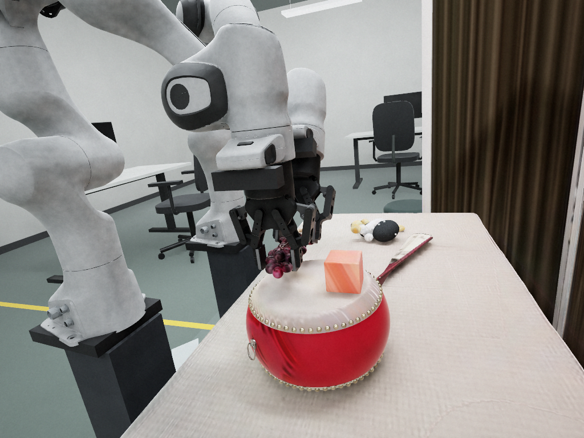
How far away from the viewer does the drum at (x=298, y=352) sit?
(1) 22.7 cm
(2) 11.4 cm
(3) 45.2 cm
(3) 45.2 cm
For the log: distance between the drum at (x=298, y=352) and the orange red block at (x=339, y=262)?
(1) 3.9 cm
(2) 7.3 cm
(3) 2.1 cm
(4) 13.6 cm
(4) 13.6 cm
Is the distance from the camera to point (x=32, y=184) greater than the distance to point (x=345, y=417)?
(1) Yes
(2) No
(1) Yes
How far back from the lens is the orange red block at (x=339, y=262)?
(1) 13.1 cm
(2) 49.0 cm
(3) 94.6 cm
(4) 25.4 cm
(2) 49.0 cm
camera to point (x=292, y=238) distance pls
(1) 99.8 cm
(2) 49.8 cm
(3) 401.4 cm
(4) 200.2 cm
(2) 49.8 cm
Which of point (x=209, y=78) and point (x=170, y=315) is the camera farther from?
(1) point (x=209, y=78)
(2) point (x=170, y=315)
(2) point (x=170, y=315)
